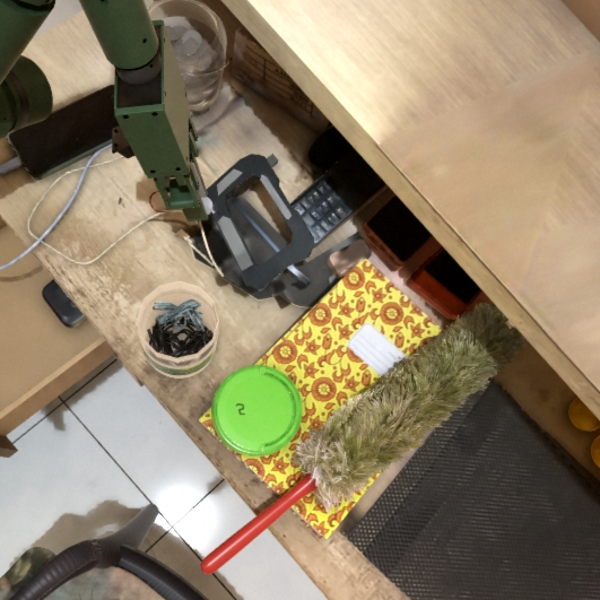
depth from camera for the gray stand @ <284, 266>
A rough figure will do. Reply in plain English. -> The scene depth at the gray stand @ <284, 266> is 32 inches.
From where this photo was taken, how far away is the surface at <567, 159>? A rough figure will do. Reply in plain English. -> In this image, the depth of the surface at <567, 159> is roughly 26 inches.
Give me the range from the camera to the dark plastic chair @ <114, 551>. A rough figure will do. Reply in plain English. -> By my estimate, the dark plastic chair @ <114, 551> is 42 inches from the camera.
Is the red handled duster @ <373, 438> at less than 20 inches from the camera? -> no
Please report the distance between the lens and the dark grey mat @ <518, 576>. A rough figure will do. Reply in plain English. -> The range from the camera to the dark grey mat @ <518, 576> is 33 inches.
